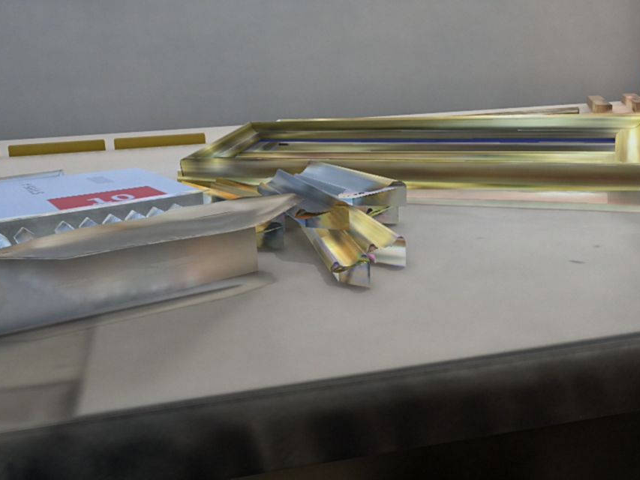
ok so point (105, 393) and the white carton box at (13, 232), which one is further away from the camera in this shot
=> The white carton box at (13, 232).
Range to point (189, 302)?
=> 27.7 centimetres.
what depth is point (292, 427) at
=> 20.1 centimetres.
how far away is point (124, 438) from the camera in this shot
=> 19.0 centimetres.
Which lies at a shorter distance from the camera: point (115, 349) or point (552, 203)?
=> Point (115, 349).
